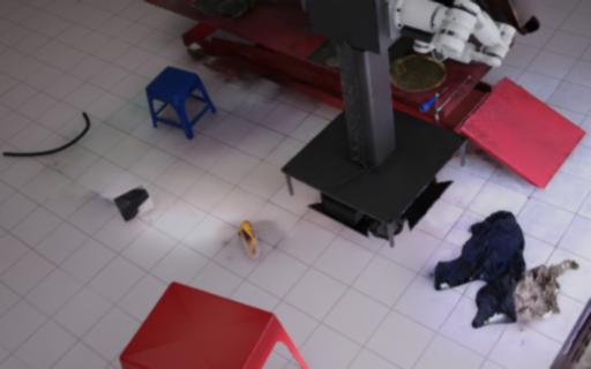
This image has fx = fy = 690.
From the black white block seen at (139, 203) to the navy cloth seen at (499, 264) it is 1.6 m.
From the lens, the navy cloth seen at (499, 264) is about 2.7 m away.
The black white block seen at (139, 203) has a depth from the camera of 3.2 m.
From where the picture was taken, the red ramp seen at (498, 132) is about 3.1 m away.
